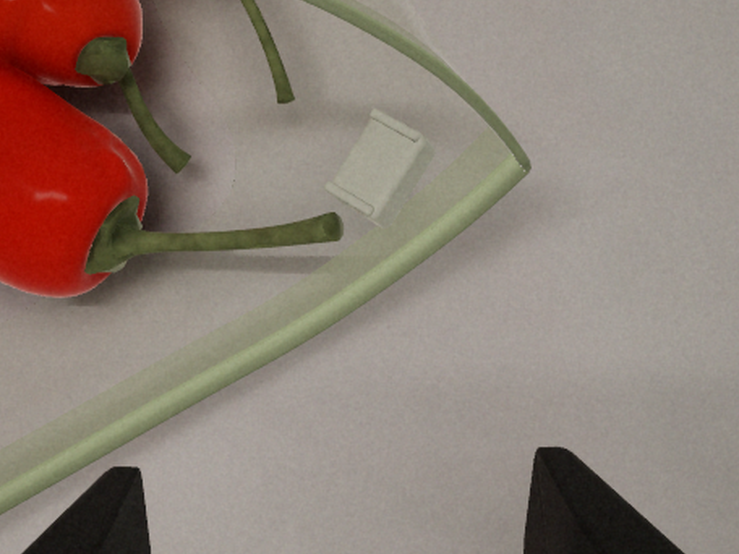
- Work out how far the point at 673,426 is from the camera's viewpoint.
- 24.3 cm
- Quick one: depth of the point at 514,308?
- 25.0 cm
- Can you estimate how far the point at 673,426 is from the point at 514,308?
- 4.2 cm
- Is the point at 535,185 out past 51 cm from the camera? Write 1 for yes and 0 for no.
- 0
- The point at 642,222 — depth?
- 25.7 cm
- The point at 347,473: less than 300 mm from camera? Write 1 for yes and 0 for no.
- 1
